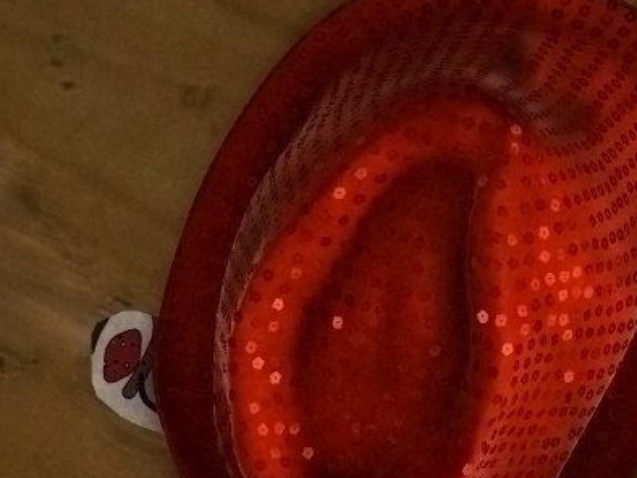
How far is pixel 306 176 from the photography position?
916mm

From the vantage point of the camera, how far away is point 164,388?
3.297ft

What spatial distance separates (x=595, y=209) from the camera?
0.914m

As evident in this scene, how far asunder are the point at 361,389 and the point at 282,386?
30mm

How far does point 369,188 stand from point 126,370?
159 mm

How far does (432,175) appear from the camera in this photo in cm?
90.5

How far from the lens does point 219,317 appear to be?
3.171ft

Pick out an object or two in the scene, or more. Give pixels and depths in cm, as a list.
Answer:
- red hat (383, 444): 92.1 cm

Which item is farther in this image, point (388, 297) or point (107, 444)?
point (107, 444)

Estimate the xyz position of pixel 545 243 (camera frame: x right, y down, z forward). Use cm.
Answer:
(8.0, 0.1, 89.3)

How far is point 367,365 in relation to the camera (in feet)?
2.988

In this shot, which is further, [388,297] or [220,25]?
[220,25]

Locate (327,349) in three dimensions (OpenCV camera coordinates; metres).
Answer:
(0.003, 0.040, 0.916)

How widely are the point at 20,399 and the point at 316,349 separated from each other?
0.155 metres

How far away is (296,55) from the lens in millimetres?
1010

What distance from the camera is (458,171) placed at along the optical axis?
0.901 m

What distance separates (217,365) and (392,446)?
85mm
